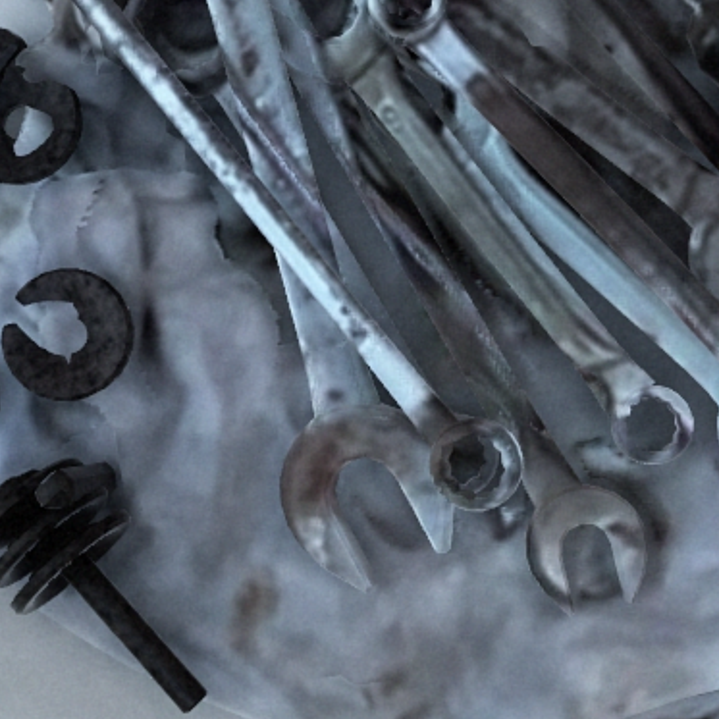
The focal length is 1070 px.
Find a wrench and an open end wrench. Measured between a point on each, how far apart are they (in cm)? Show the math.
Wrench: pixel (527, 274), depth ≈ 24.8 cm
Open end wrench: pixel (515, 58), depth ≈ 25.6 cm
Difference in the image plane ≈ 5.3 cm
Depth difference = 25.6 − 24.8 = 0.8 cm
Straight-line distance = √(difference in the image plane² + depth difference²) = √(5.3² + 0.8²) = 5.4 cm
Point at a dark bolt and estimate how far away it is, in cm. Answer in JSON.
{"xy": [66, 498], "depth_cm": 22.6}
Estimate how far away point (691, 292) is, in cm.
24.0
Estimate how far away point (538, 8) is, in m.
0.255
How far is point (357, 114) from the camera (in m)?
0.256
